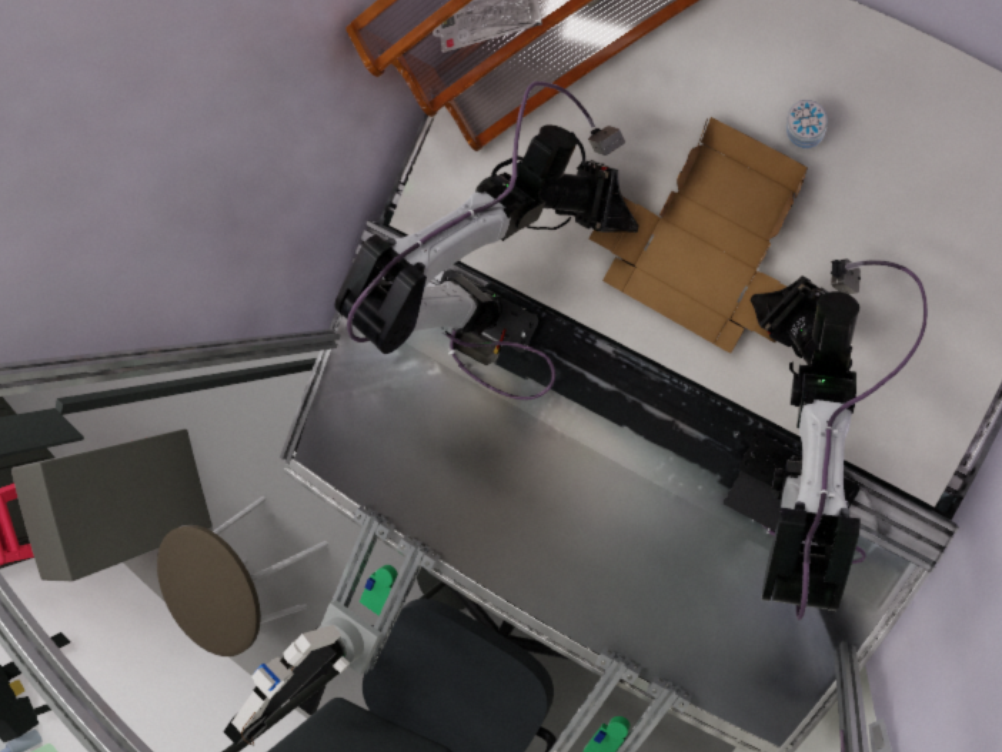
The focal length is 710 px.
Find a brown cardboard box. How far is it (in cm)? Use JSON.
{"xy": [714, 199], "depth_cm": 112.2}
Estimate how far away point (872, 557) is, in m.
1.06
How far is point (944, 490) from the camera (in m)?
1.02
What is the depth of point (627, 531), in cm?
120.4
